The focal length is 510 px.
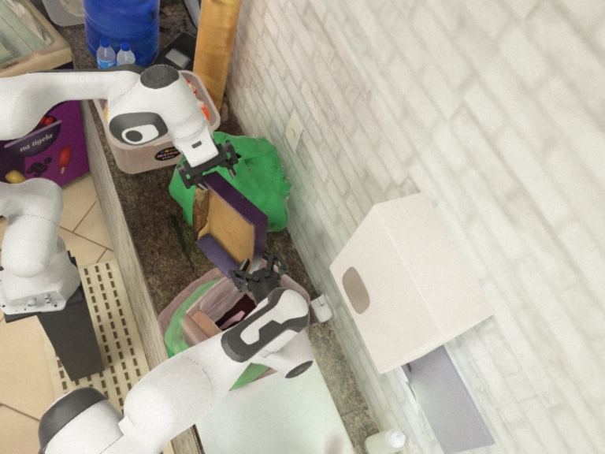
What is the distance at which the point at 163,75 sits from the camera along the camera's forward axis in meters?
0.948

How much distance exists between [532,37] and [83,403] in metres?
0.858

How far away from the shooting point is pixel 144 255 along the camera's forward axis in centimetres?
162.5

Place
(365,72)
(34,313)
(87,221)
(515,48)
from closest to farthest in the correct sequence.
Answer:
(515,48)
(365,72)
(34,313)
(87,221)

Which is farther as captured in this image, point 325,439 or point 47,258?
point 325,439

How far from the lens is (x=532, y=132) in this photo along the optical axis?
0.807 metres

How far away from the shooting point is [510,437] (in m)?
1.024

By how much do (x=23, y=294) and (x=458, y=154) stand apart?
1.188 m

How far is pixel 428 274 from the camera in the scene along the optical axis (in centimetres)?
97.8

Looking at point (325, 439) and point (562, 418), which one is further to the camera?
point (325, 439)

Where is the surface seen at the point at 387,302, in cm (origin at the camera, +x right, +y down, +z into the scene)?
(17.8, 15.8, 106.6)

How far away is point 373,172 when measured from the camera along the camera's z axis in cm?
123.9

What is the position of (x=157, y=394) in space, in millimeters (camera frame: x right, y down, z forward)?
(-209, 242, 734)

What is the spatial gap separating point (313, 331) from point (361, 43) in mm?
908

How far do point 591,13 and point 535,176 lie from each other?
0.248 meters

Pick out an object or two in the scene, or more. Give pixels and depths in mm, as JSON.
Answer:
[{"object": "small white block", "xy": [320, 305], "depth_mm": 1616}]

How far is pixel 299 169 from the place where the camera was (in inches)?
63.19

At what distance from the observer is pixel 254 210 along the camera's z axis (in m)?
1.177
